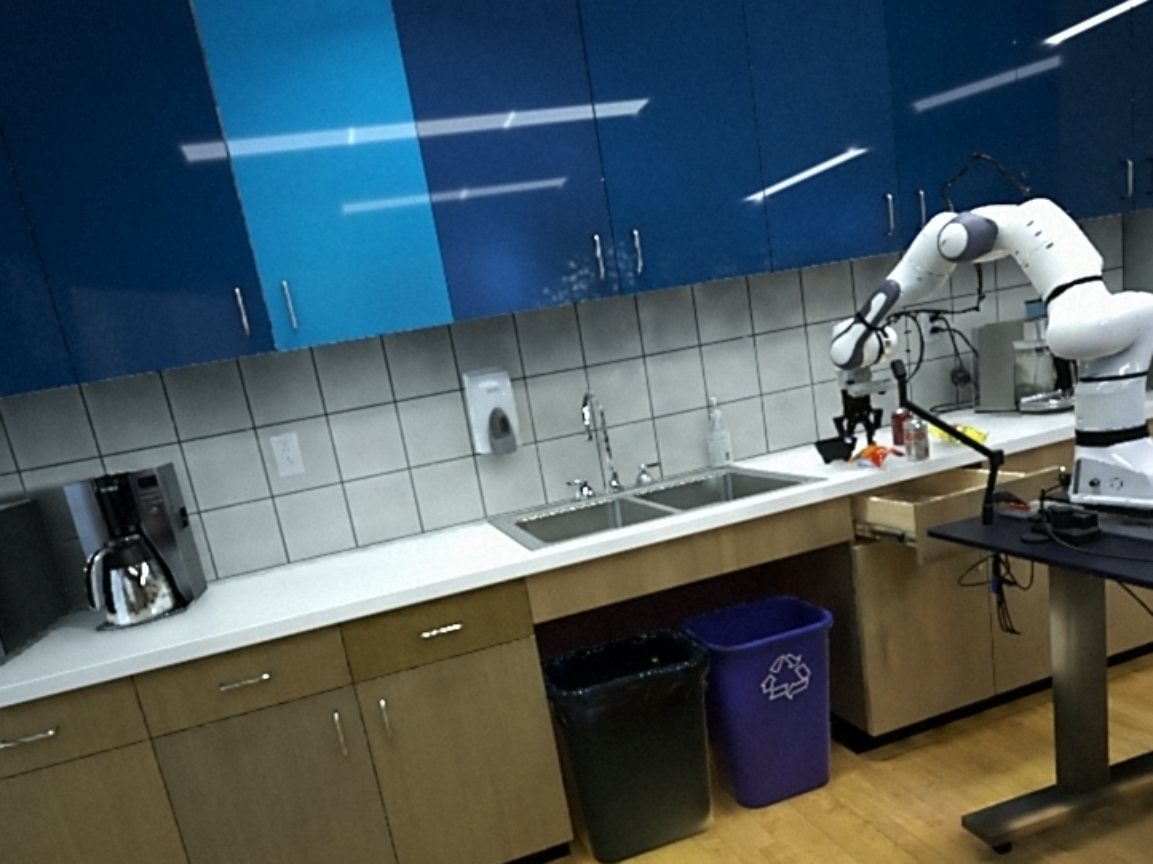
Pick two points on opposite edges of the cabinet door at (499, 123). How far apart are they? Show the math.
Actual span ~ 45.3 cm
Opposite edges: (416, 137), (592, 109)
Span in the image = sqrt((592 - 416)**2 + (137 - 109)**2) = 178 px
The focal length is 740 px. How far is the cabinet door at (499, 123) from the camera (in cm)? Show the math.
Depth = focal length * actual span / span in the image = 740 * 45.3 / 178 = 188.3 cm
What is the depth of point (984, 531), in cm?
157.0
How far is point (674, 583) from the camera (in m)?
1.88
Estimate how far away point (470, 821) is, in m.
1.83
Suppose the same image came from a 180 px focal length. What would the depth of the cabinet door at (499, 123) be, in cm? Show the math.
Depth = focal length * actual span / span in the image = 180 * 45.3 / 178 = 45.8 cm
